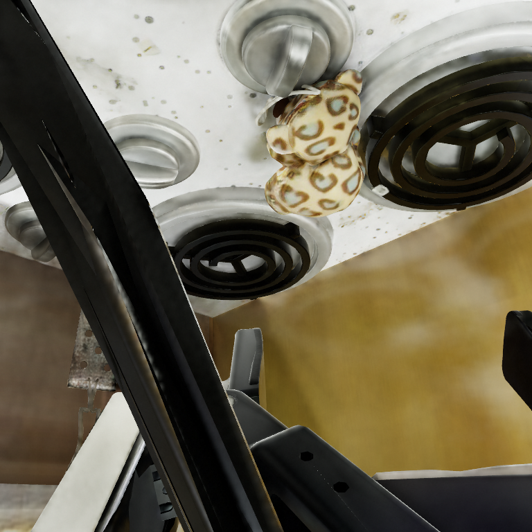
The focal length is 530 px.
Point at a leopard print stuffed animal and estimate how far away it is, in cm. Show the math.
Pixel: (333, 163)
Edges: (308, 85), (312, 217)
Span in pixels = sqrt((312 - 308)^2 + (217 - 85)^2) = 132 px
Physical span ≈ 5.7 cm
Depth = focal length * physical span / span in pixels = 530 * 5.7 / 132 = 22.9 cm
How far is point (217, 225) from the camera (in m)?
0.32
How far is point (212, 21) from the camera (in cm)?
20.7
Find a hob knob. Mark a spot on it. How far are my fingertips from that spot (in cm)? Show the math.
Where the fingertips would meet: at (377, 333), depth ≈ 16.8 cm
Hob knob: at (303, 52), depth ≈ 19.9 cm
Forward = object depth - fingertip depth = 19.9 - 16.8 = 3.1 cm
Right of the fingertips ≈ -2.1 cm
Down from the fingertips ≈ -10.1 cm
Distance = sqrt(forward^2 + right^2 + down^2) = sqrt(3.1^2 + (-2.1)^2 + (-10.1)^2) = 10.8 cm
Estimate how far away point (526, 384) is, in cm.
14.6
